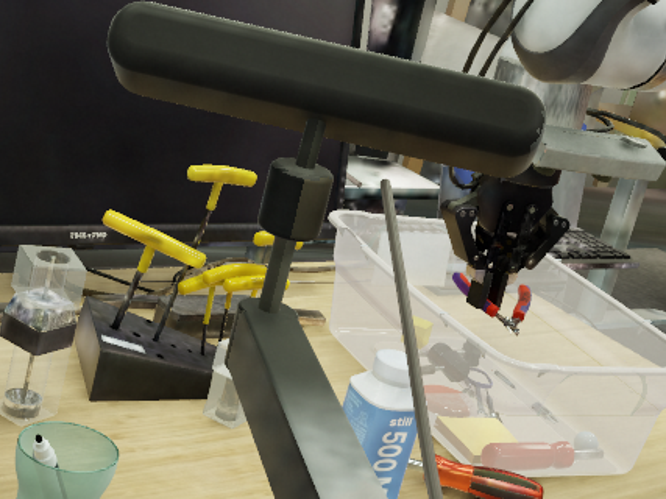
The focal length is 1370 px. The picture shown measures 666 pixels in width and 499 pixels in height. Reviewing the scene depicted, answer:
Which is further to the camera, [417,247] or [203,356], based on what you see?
[417,247]

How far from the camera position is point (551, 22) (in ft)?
3.44

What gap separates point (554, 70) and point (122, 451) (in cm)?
49.6

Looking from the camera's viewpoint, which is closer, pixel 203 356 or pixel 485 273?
pixel 485 273

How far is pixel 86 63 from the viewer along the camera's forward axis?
4.618ft

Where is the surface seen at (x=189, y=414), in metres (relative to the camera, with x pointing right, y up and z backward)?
(-0.136, -0.157, -1.301)

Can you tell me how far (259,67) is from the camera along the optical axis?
20.72 inches

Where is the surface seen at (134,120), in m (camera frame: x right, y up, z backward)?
(-0.211, 0.137, -1.459)

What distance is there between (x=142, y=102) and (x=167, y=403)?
0.34 m

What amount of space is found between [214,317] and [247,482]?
0.989 ft

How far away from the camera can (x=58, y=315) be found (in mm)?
1179

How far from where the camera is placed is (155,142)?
1.48 m

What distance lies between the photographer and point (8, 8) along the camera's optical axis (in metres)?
1.34

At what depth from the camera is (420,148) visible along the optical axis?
1.768 ft

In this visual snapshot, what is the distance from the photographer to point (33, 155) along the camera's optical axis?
1.39 meters

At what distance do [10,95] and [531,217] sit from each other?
52.7cm

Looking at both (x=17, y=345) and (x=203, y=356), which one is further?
(x=203, y=356)

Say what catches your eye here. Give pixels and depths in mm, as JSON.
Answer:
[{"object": "yellow hex keys", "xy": [183, 250], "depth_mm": 1294}]
